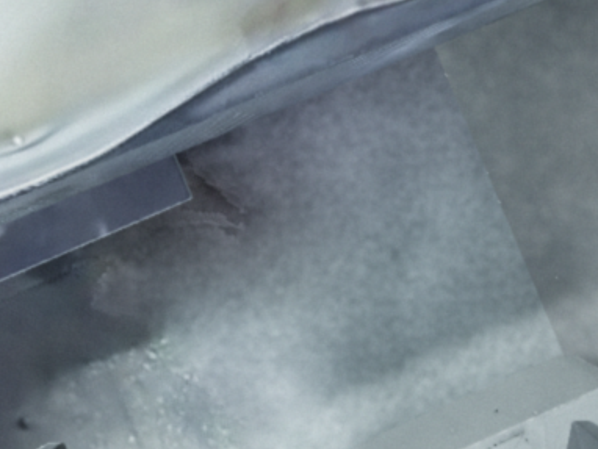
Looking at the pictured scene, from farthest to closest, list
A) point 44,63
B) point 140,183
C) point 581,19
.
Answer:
point 581,19 → point 140,183 → point 44,63

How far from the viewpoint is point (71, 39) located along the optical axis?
34.4cm

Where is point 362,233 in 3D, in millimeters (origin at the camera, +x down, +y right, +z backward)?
(18, 123, -1151)

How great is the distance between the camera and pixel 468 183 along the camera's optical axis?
1145mm

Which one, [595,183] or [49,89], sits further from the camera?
[595,183]

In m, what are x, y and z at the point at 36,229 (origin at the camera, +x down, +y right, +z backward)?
(0.005, -0.308, -0.715)

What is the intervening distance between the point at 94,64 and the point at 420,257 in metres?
0.893

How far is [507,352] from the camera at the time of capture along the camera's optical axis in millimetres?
1150

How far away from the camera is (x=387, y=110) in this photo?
114.5cm

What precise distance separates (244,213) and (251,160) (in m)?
0.104

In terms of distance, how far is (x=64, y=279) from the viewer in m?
1.162

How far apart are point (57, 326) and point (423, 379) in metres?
0.710

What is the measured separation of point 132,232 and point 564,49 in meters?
0.915

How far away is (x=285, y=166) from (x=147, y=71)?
80.9 centimetres

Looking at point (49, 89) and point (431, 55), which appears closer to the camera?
point (49, 89)

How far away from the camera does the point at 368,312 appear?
1.153 metres

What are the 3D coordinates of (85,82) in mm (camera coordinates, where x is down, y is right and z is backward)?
(-82, -123, -345)

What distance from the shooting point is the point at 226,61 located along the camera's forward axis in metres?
0.347

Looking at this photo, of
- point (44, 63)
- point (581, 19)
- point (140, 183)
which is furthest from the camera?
point (581, 19)

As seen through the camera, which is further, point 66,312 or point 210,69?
point 66,312

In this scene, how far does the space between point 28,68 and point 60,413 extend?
98.4cm

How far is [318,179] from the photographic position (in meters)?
1.150

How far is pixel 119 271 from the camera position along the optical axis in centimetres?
116.0
